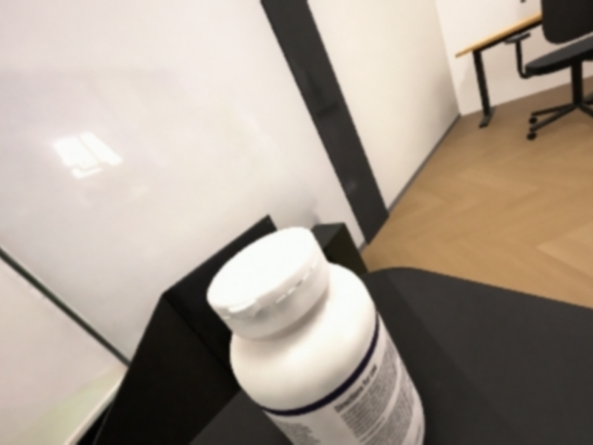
does point column 550, row 302 exceed 20 cm in distance from the camera Answer: No.
distance from point column 107, row 387 to point column 443, row 349? Report lengths in centimeters. Answer: That's roughly 97.2 cm.
how far apart point column 578, row 227 and point column 550, row 302
Report lengths in centimeters. Answer: Best guess: 132.5 cm.
Tell me the distance from the viewpoint to point column 220, row 87. Report lengths in centimeters. Answer: Point column 220, row 87 sits about 102.1 cm away.
Report the depth value at point column 443, row 349. Report lengths in centimeters. Answer: Close to 12.8 cm.
Roughly how much farther back than point column 107, row 387 is point column 578, row 227? Report lengths in centimeters. Answer: 16.7 cm.
Say the depth of point column 340, row 251. Report lengths in centimeters. Answer: I'd estimate 100.8 cm.
What's the straight distance from point column 518, row 337 over to point column 220, row 87? Report lengths in centimeters. Answer: Roughly 114.8 cm.
